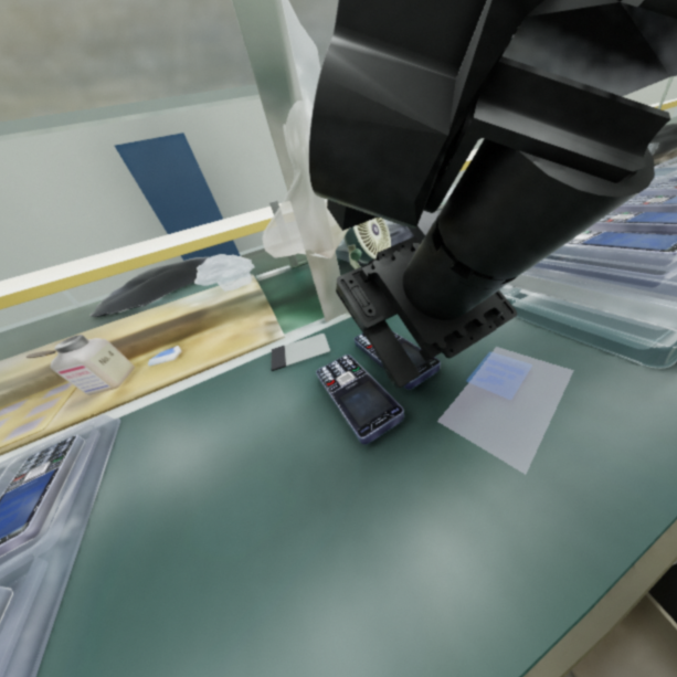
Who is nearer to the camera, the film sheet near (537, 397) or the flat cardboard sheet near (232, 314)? the film sheet
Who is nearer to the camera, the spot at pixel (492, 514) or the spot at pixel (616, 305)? the spot at pixel (492, 514)
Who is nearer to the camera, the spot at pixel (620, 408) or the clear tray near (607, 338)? the spot at pixel (620, 408)
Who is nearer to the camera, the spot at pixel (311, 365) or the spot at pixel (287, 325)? the spot at pixel (311, 365)
